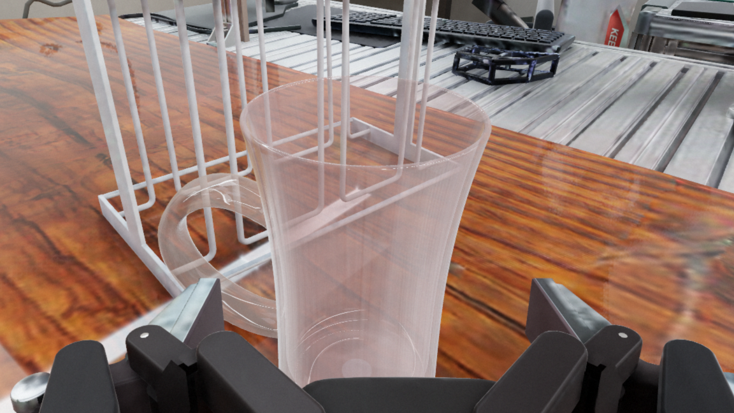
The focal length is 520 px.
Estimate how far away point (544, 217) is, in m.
0.365
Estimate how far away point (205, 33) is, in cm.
82.2
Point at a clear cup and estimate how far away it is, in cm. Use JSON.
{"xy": [369, 217], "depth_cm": 15.1}
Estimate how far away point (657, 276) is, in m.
0.309
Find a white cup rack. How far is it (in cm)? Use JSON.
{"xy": [92, 55], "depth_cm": 25.2}
